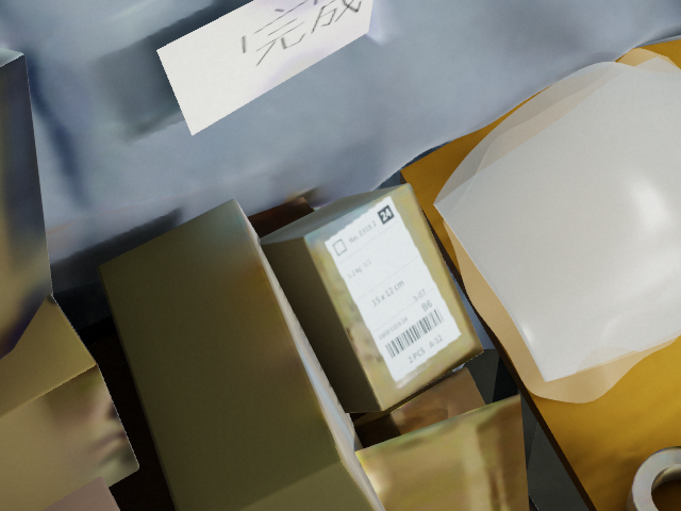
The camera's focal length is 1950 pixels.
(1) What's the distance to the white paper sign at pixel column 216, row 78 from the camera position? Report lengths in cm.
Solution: ~129 centimetres
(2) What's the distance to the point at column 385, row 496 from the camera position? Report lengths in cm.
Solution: ~142 centimetres
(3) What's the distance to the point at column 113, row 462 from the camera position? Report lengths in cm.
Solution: ~132 centimetres
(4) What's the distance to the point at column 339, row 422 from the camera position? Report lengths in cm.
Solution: ~141 centimetres
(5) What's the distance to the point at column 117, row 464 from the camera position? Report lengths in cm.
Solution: ~133 centimetres
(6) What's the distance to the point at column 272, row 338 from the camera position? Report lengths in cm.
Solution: ~138 centimetres
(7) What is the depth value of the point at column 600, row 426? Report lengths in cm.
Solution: ~163 centimetres
